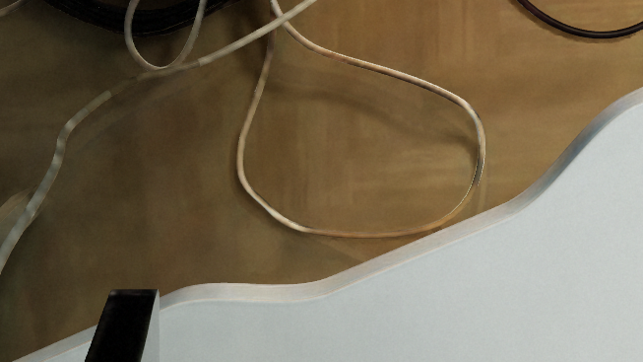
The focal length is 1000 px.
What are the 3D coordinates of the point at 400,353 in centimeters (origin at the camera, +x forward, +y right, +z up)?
(56.3, 4.4, -9.7)

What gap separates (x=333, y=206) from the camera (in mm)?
1337

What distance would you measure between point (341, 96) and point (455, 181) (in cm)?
18.8

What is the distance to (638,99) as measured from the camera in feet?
1.674

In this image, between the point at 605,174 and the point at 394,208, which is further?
the point at 394,208

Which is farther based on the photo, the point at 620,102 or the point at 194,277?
the point at 194,277

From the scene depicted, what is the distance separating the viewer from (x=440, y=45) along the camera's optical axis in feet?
4.109

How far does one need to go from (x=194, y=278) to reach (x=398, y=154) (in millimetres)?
337

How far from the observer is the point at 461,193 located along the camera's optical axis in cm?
131.9

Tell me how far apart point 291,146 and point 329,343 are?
761 millimetres

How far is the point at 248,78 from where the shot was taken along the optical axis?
1283 mm

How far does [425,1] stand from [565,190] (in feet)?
2.449

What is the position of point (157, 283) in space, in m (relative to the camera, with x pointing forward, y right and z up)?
(1.395, -0.231, -0.144)

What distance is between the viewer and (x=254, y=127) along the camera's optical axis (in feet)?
4.284

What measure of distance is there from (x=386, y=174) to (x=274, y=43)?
0.745 ft

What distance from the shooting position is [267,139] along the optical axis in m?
1.310

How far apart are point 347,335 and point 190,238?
0.829 meters

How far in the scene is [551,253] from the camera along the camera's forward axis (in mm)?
536

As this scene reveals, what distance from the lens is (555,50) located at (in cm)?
124.5

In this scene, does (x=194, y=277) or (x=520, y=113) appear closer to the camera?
(x=520, y=113)

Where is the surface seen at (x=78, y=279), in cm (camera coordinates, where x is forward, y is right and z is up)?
(140.2, -34.5, -14.0)

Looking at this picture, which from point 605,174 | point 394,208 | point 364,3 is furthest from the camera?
point 394,208

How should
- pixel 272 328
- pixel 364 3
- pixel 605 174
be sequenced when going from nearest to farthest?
pixel 605 174 < pixel 272 328 < pixel 364 3
